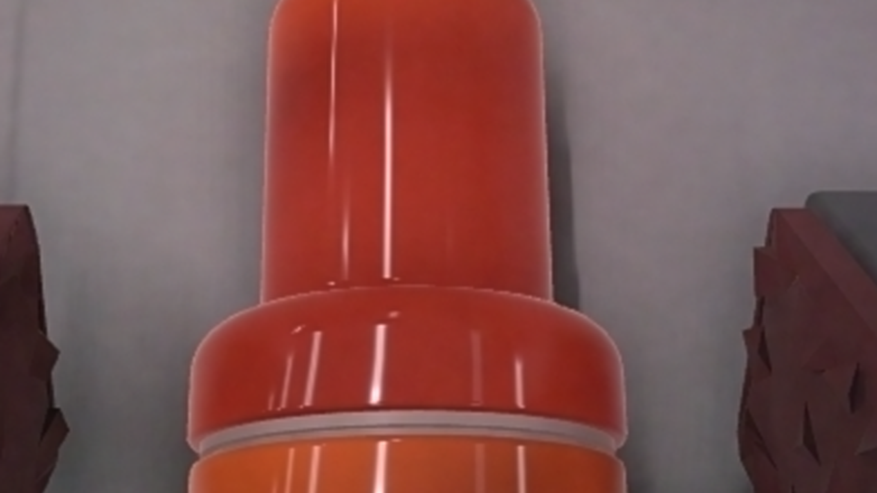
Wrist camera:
For the TCP to aim directly at the surface at (427,34), the required in-plane correction is 2 millimetres to the right and 17 millimetres up.
Seen from the wrist camera, the surface at (299,59) is offset from the fingertips by 6 millimetres to the left.
The TCP, moving up or down in the tool frame to center on the surface at (299,59), needs to go 15 millimetres up.
In this image, the depth of the surface at (299,59) is roughly 75 millimetres.
